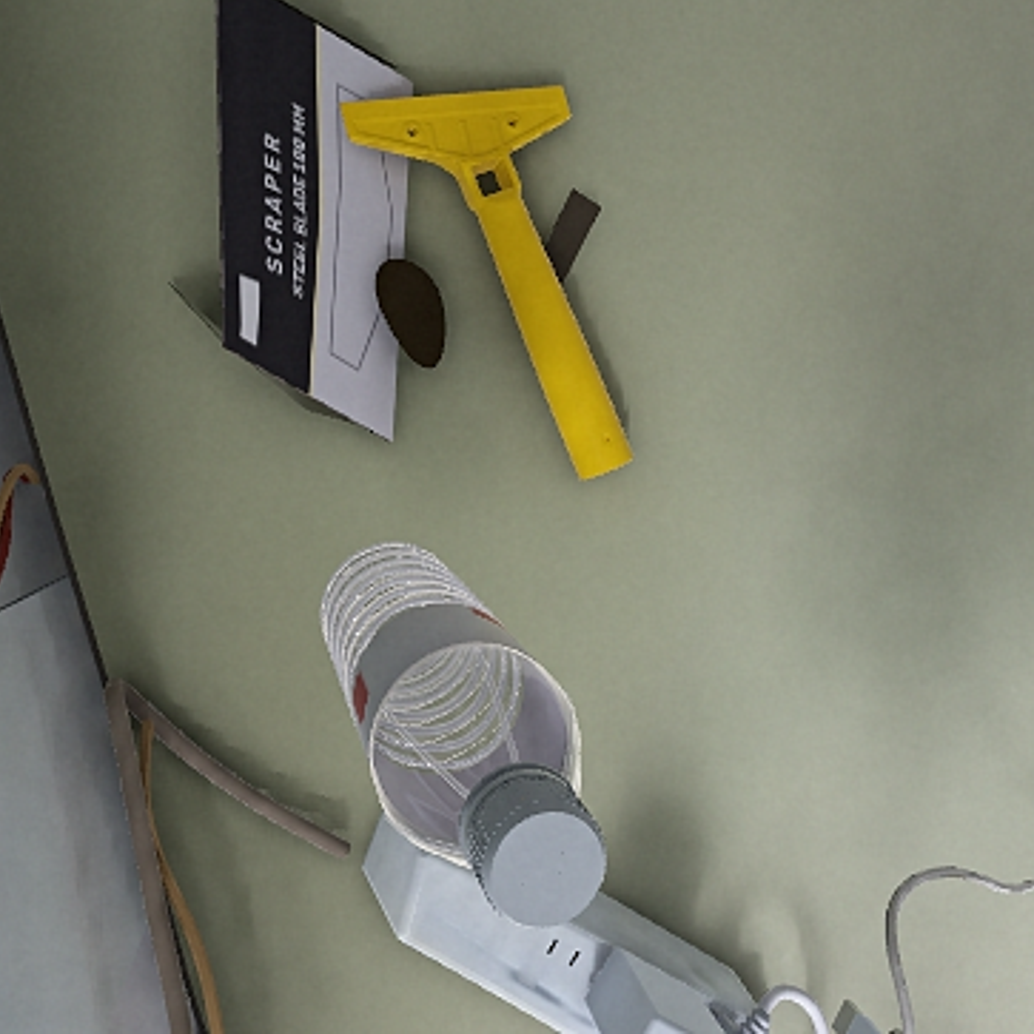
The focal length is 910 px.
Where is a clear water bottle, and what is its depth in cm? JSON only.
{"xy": [442, 764], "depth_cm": 24.8}
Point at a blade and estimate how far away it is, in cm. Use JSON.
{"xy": [562, 254], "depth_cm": 44.8}
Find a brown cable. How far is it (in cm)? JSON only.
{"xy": [138, 813], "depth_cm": 36.2}
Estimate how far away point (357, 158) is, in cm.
40.9
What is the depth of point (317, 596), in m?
0.423
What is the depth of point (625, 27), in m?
0.457
